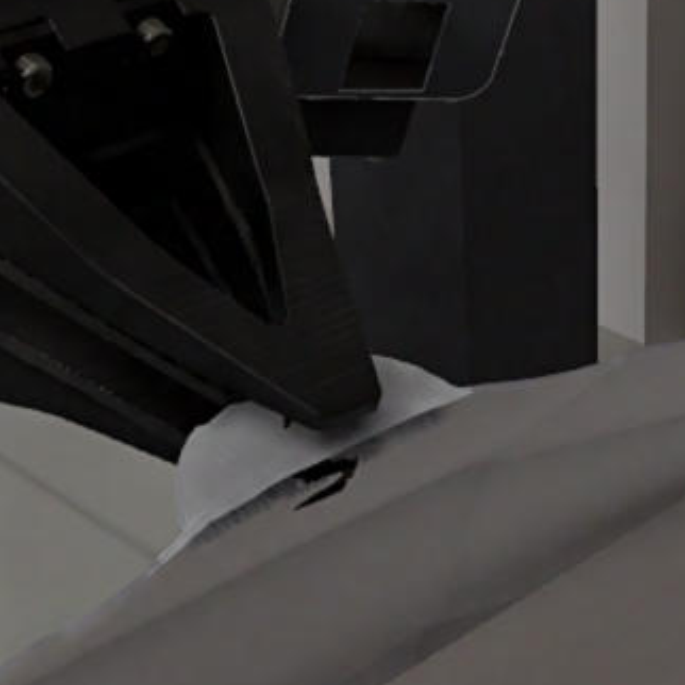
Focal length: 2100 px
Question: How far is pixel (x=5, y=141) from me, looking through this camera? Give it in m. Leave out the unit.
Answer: 0.273

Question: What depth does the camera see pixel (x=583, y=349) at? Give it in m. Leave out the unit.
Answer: 0.645

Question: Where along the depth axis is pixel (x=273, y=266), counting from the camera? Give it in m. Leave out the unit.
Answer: 0.285

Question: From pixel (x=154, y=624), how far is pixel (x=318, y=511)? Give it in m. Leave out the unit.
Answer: 0.027

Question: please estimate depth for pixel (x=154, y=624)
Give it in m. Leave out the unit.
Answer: 0.289

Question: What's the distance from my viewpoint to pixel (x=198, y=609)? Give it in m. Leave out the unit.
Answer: 0.295

